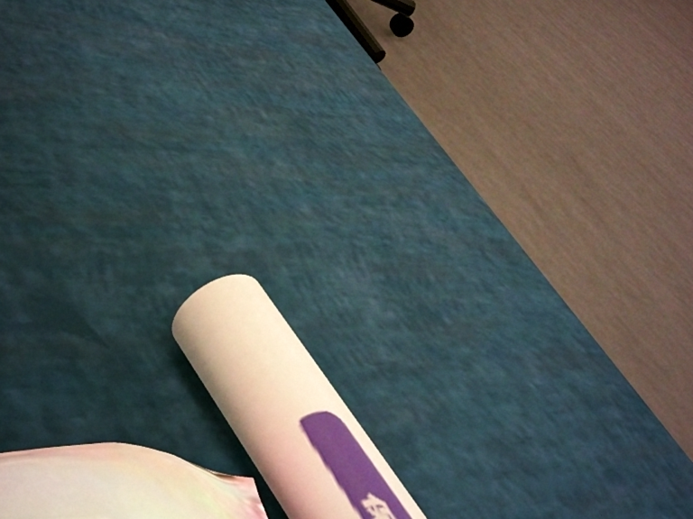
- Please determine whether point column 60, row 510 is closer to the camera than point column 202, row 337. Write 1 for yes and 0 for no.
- 1
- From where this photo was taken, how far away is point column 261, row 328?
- Approximately 390 millimeters.
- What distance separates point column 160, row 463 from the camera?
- Approximately 336 millimeters.
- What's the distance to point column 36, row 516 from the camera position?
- Approximately 295 millimeters.
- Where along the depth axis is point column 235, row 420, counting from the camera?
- Approximately 381 millimeters.
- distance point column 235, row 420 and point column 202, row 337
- Approximately 33 millimeters.
